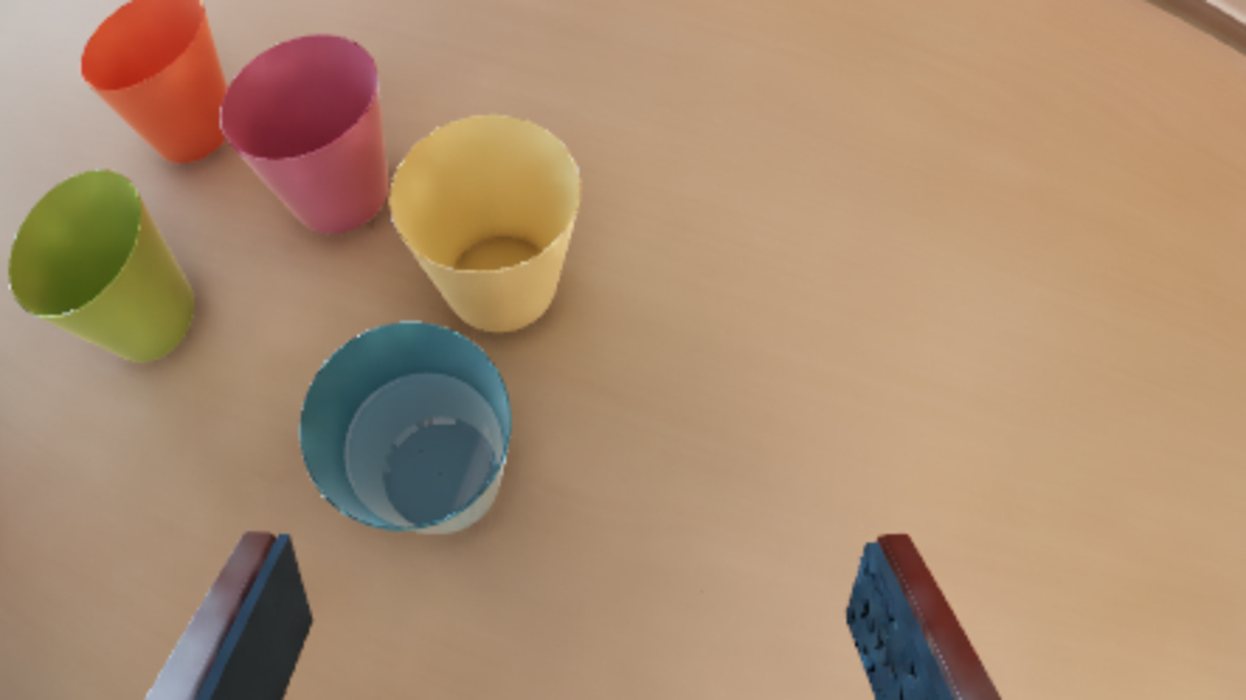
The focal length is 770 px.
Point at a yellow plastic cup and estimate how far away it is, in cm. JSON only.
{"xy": [524, 184], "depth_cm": 34.3}
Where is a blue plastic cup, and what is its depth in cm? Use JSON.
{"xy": [426, 392], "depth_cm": 30.1}
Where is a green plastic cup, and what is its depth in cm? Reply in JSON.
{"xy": [122, 276], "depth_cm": 28.2}
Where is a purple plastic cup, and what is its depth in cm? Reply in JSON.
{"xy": [338, 158], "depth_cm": 31.7}
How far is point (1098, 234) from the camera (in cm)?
39.3
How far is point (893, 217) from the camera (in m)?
0.392
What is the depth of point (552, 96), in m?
0.419
